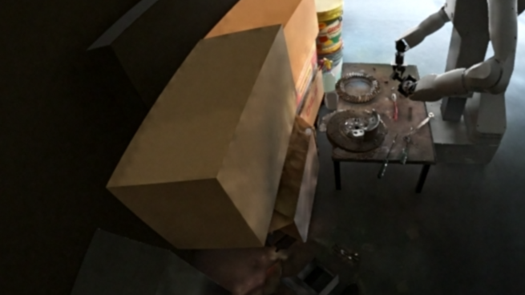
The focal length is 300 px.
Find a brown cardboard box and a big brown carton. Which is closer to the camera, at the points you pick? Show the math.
Brown cardboard box: pixel (296, 173), depth ≈ 118.6 cm
Big brown carton: pixel (168, 177), depth ≈ 65.3 cm
Compare the depths: 65.3 < 118.6
Closer to the camera: big brown carton
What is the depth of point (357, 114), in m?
1.58
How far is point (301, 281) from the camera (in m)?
1.26
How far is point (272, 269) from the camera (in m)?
1.48
